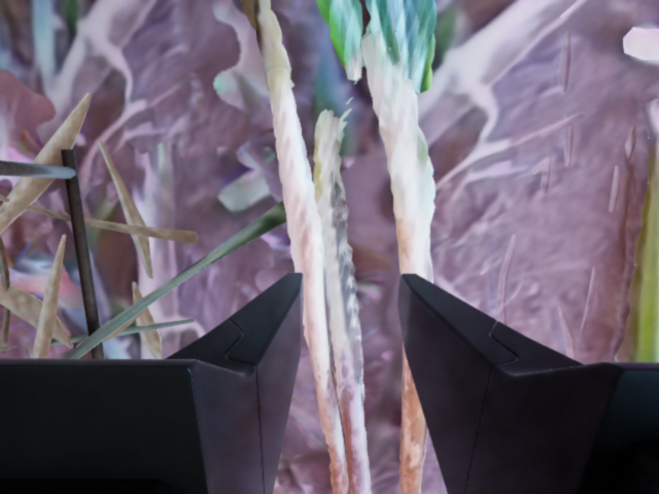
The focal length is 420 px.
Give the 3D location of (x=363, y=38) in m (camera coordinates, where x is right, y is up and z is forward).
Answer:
(0.020, 0.122, 0.244)

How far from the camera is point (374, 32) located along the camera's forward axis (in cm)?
22.9

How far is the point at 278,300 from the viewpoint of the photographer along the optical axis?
0.090 metres

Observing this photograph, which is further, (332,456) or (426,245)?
(332,456)

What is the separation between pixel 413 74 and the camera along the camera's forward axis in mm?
235

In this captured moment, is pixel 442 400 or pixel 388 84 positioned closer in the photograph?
pixel 442 400

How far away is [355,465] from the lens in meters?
0.252

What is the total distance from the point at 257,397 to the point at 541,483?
0.041 meters

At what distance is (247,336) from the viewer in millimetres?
73

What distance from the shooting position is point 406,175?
24.0 centimetres

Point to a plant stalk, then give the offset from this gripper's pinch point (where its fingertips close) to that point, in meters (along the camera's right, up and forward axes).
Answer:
[320,357], offset (-0.011, -0.056, 0.144)

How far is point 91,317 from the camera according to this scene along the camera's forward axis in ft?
0.939

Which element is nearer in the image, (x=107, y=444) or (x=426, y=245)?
(x=107, y=444)

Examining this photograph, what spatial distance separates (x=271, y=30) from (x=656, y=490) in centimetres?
25.3

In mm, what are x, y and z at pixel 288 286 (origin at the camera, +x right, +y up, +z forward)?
(-10, -9, 99)

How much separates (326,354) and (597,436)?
0.743 feet

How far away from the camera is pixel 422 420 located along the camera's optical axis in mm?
275

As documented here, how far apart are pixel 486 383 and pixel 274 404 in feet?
0.124
